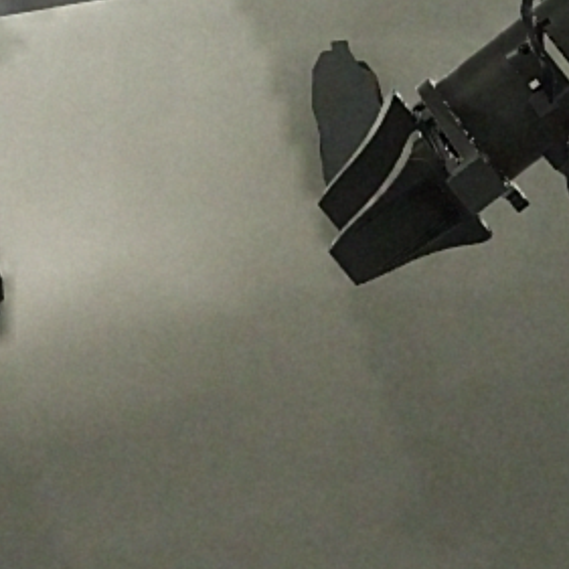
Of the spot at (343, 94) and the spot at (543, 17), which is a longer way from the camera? spot at (343, 94)
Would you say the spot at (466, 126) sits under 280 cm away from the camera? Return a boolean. true
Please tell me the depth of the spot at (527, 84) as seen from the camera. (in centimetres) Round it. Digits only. 117
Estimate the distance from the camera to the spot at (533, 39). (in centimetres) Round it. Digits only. 112
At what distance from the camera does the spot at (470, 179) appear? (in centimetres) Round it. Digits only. 112
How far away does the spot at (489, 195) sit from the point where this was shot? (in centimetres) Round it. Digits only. 112
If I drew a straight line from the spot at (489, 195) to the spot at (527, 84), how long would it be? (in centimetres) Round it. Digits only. 7
